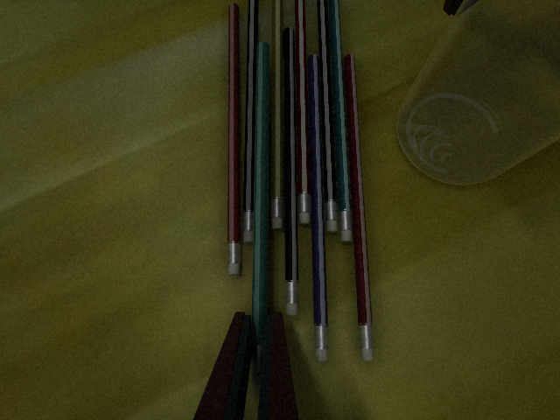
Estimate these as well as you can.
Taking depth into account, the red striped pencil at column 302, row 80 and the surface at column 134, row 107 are 10.8 cm apart.
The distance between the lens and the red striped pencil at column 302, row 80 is 20.7 cm.
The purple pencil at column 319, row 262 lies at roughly 17.7 cm from the camera.
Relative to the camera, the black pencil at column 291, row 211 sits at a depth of 18.4 cm.
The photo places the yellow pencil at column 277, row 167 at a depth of 19.2 cm.
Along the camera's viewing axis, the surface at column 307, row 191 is 18.7 cm out.
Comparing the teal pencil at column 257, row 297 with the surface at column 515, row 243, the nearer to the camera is the teal pencil at column 257, row 297.
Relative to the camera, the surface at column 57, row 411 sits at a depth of 16.5 cm.
